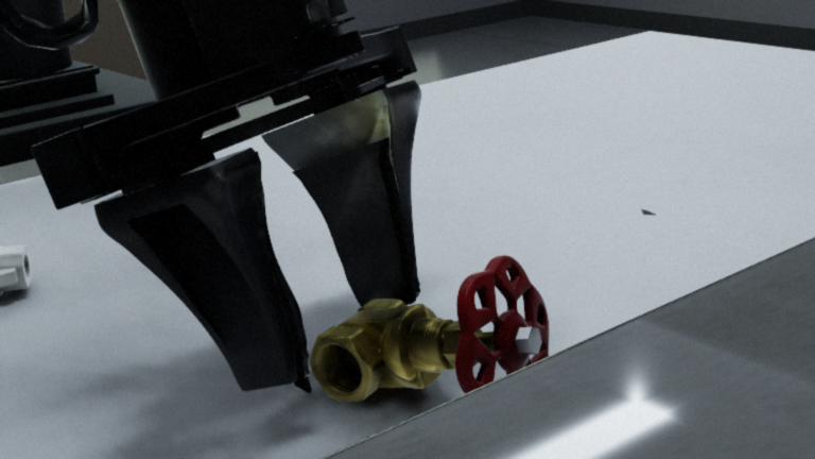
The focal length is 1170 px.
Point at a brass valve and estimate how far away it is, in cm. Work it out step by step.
Position in the image: (345, 366)
Edge pixels: (317, 382), (544, 302)
Size in pixels = sqrt((544 - 317)**2 + (382 - 302)**2) = 241 px
Physical size ~ 7.7 cm
Distance = focal length * physical size / size in pixels = 1170 * 7.7 / 241 = 37.4 cm
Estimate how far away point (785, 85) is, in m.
0.74
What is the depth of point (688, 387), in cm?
16.9
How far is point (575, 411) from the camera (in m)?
0.16
